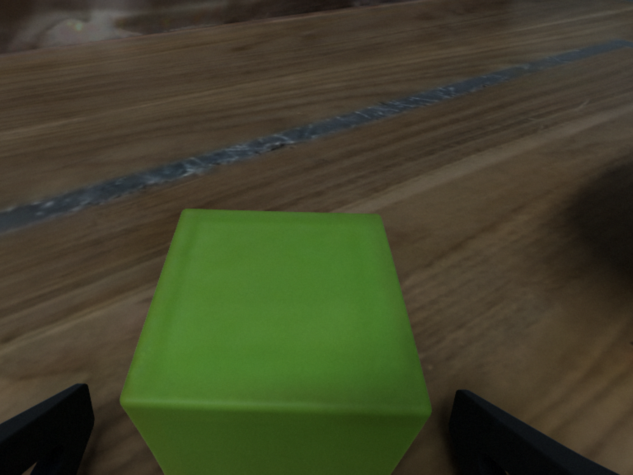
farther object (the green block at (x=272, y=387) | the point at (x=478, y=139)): The point at (x=478, y=139).
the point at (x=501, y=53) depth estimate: 39.6 centimetres.
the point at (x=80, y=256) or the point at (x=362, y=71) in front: The point at (x=80, y=256).
